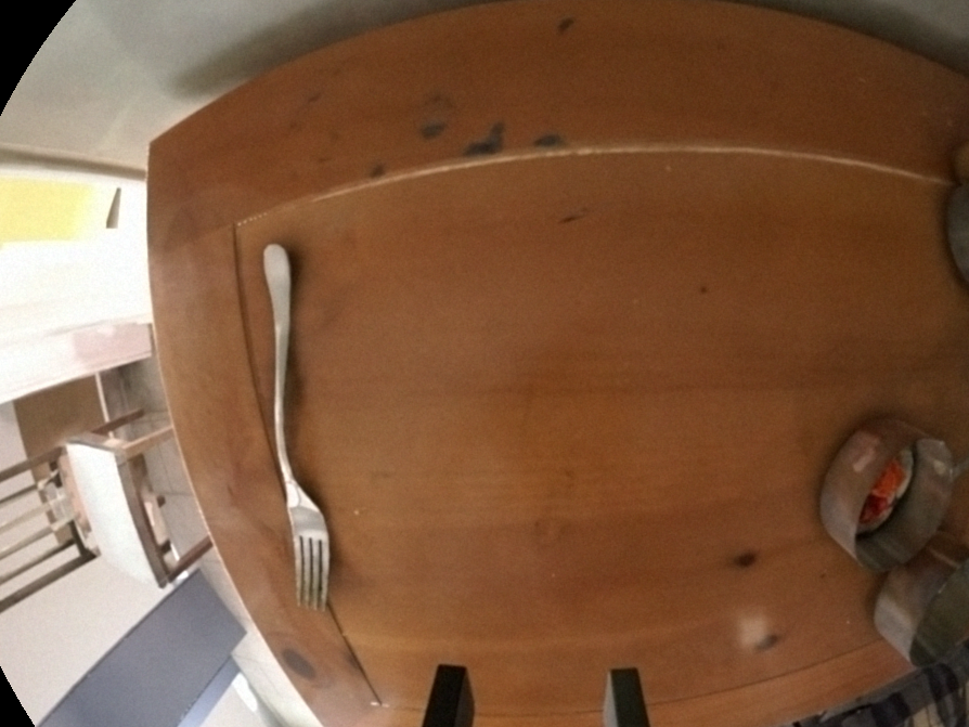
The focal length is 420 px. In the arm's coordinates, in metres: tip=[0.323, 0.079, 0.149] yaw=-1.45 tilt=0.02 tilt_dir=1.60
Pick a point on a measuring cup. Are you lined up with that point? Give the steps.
Measuring cup: pixel (911, 515)
Spot straight below the gripper: (547, 516)
Gap right in the picture ~ 0.200 m
Gap up in the picture ~ -0.008 m
Picture right, in the arm's axes = (cos(yaw), sin(yaw)) = (cos(-1.45), sin(-1.45)) = (0.121, -0.993)
Picture up, in the arm's axes = (-sin(yaw), cos(yaw)) = (0.993, 0.121)
Move = gap right * picture right + gap up * picture up = 0.200 * (0.121, -0.993) + (-0.008) * (0.993, 0.121) = (0.016, -0.200) m
New position = tip + move = (0.323, 0.079) + (0.016, -0.200) = (0.339, -0.121) m
Distance to move = sqrt(0.016**2 + (-0.200)**2) = 0.201 m
Lined up (within 0.02 m)? 0.201 >= 0.02, so no
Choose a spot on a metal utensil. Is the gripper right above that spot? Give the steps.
Metal utensil: pixel (280, 268)
Spot straight below the gripper: (547, 516)
Gap right in the picture ~ -0.117 m
Gap up in the picture ~ 0.113 m
Picture right, in the arm's axes = (cos(yaw), sin(yaw)) = (cos(-1.45), sin(-1.45)) = (0.121, -0.993)
Picture up, in the arm's axes = (-sin(yaw), cos(yaw)) = (0.993, 0.121)
Move = gap right * picture right + gap up * picture up = -0.117 * (0.121, -0.993) + 0.113 * (0.993, 0.121) = (0.098, 0.130) m
New position = tip + move = (0.323, 0.079) + (0.098, 0.130) = (0.421, 0.209) m
Distance to move = sqrt(0.098**2 + 0.130**2) = 0.163 m
Lined up (within 0.02 m)? 0.163 >= 0.02, so no
